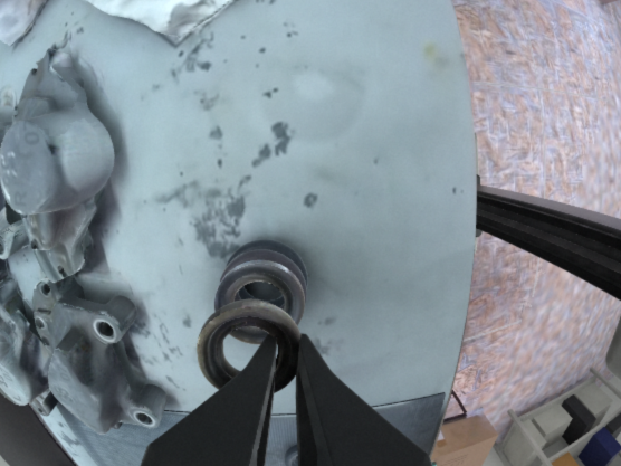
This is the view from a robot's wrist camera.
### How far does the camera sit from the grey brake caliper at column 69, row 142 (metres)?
The grey brake caliper at column 69, row 142 sits about 0.096 m away.

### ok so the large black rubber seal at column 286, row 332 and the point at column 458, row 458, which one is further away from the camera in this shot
The point at column 458, row 458 sits farther back.

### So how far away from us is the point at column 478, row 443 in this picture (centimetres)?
89.1 cm, roughly.

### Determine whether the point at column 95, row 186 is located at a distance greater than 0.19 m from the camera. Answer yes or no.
no

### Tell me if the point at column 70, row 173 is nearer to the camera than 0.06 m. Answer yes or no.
no

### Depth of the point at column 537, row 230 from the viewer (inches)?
Roughly 18.1 in.

